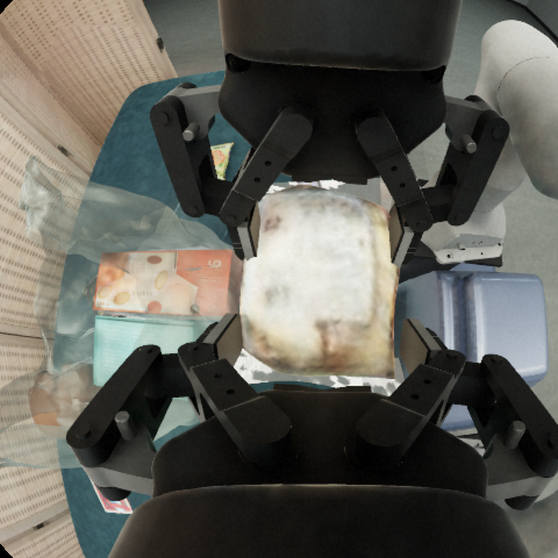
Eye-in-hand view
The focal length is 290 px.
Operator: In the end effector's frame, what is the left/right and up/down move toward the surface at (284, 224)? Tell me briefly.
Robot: Move the gripper 2.1 cm left and 5.4 cm up.
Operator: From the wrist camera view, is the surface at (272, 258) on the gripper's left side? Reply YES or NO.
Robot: YES.
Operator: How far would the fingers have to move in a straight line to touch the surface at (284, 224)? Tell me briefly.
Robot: That's about 6.1 cm.
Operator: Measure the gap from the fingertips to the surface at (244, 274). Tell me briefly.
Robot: The fingertips are 5.2 cm from the surface at (244, 274).
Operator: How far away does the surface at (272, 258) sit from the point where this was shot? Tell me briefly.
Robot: Roughly 15.0 cm from the viewpoint.
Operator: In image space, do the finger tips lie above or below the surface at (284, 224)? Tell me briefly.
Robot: In the picture, the finger tips are below the surface at (284, 224).
